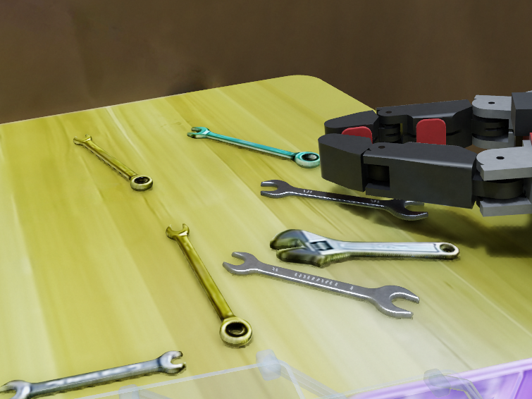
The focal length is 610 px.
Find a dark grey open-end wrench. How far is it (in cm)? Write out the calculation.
Position in the image: (289, 191)
Opposite edges: (277, 189), (428, 213)
Size in the image = √((428 − 277)² + (213 − 189)²) = 153 px
Physical size ≈ 14.4 cm
Distance = focal length × physical size / size in the image = 610 × 14.4 / 153 = 57.4 cm
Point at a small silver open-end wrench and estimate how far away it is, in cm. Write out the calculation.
Position in the image: (22, 390)
Opposite edges: (16, 393), (170, 361)
Size in the image = √((170 − 16)² + (393 − 361)²) = 157 px
Physical size ≈ 10.1 cm
Distance = focal length × physical size / size in the image = 610 × 10.1 / 157 = 39.2 cm
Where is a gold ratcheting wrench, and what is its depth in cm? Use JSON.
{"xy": [191, 255], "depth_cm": 51.9}
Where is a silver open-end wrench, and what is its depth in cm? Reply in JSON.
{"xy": [380, 299], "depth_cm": 46.0}
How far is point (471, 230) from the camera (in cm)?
54.7
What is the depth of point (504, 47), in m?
1.12
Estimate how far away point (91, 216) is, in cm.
59.0
